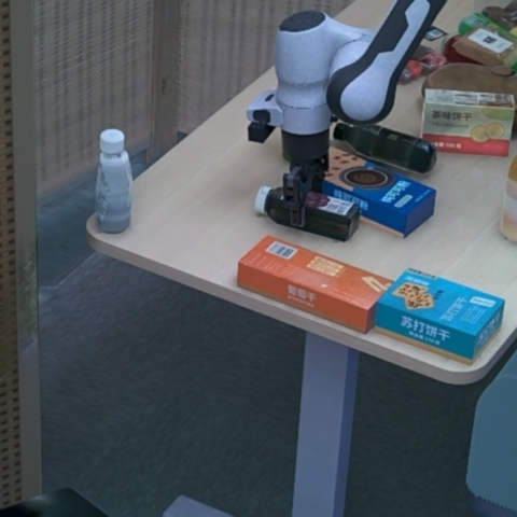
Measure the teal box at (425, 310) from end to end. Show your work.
Actual size ≈ 18.0 cm
Endpoints: (382, 296), (496, 335)
Size in the image = √((496 − 382)² + (335 − 296)²) = 120 px
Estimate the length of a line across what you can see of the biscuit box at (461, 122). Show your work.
Actual size ≈ 15.1 cm
Endpoints: (422, 119), (511, 126)
Size in the image = √((511 − 422)² + (126 − 119)²) = 89 px
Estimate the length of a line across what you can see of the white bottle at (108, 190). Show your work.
Actual size ≈ 5.6 cm
Endpoints: (95, 190), (132, 191)
Size in the image = √((132 − 95)² + (191 − 190)²) = 37 px
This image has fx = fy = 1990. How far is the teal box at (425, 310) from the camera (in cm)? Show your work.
Distance from the camera = focal length × actual size ÷ size in the image = 1990 × 18.0 ÷ 120 = 298.5 cm
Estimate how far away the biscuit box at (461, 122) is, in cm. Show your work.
Distance from the camera = focal length × actual size ÷ size in the image = 1990 × 15.1 ÷ 89 = 337.6 cm
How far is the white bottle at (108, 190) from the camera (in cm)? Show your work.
Distance from the camera = focal length × actual size ÷ size in the image = 1990 × 5.6 ÷ 37 = 301.2 cm
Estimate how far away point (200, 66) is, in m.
4.528
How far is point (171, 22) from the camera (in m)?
4.466
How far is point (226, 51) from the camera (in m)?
4.501
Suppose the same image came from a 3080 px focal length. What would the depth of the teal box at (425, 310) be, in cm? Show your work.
Distance from the camera = focal length × actual size ÷ size in the image = 3080 × 18.0 ÷ 120 = 462.0 cm
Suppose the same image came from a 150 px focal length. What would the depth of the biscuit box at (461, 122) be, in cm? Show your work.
Distance from the camera = focal length × actual size ÷ size in the image = 150 × 15.1 ÷ 89 = 25.4 cm
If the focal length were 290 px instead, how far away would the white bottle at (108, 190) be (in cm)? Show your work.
Distance from the camera = focal length × actual size ÷ size in the image = 290 × 5.6 ÷ 37 = 43.9 cm
